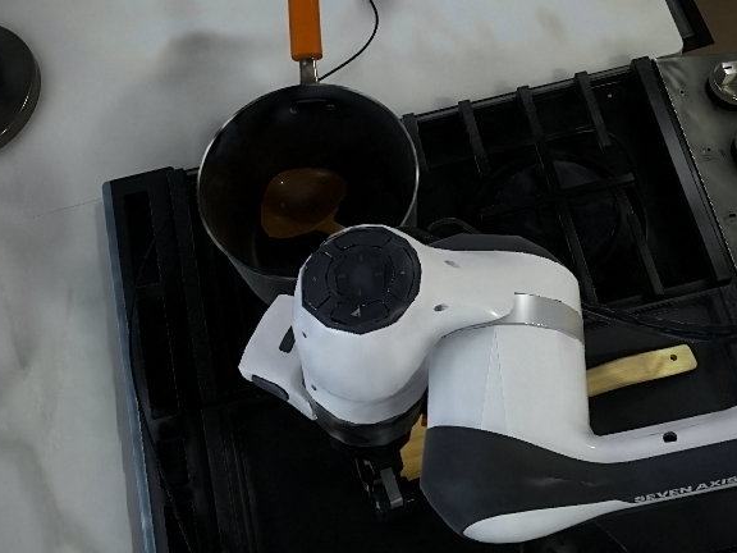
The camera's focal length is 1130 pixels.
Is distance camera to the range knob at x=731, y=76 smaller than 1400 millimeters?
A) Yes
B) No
A)
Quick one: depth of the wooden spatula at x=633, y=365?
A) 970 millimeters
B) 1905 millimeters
A)
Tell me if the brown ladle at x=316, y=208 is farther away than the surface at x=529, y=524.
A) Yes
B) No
A)
